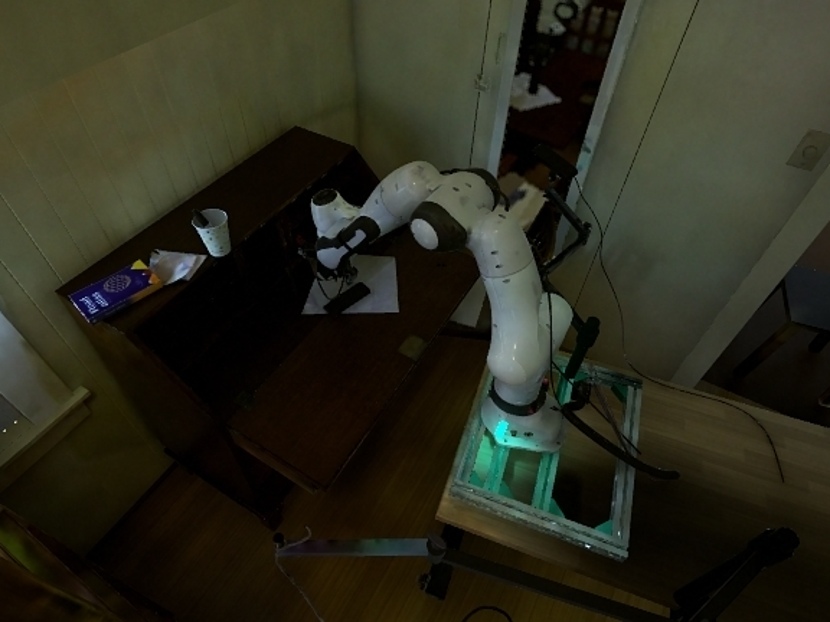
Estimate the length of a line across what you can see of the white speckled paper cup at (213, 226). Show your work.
Actual size ≈ 12.9 cm
Edges: (204, 210), (228, 252)
Size in the image = √((228 - 204)² + (252 - 210)²) = 48 px
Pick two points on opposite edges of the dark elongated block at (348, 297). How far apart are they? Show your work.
Actual size ≈ 15.5 cm
Edges: (328, 312), (365, 286)
Size in the image = √((365 - 328)² + (312 - 286)²) = 45 px
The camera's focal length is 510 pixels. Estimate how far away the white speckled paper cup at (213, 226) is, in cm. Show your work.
Distance = focal length · actual size / size in the image = 510 · 12.9 / 48 = 137.1 cm
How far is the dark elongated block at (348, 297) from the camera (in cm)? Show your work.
Distance = focal length · actual size / size in the image = 510 · 15.5 / 45 = 175.7 cm
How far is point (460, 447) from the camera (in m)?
1.36
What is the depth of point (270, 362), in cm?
152.0
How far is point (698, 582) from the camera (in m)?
1.03
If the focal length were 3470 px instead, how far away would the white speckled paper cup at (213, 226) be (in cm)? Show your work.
Distance = focal length · actual size / size in the image = 3470 · 12.9 / 48 = 932.6 cm
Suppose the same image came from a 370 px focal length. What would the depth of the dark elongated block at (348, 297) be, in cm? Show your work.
Distance = focal length · actual size / size in the image = 370 · 15.5 / 45 = 127.4 cm
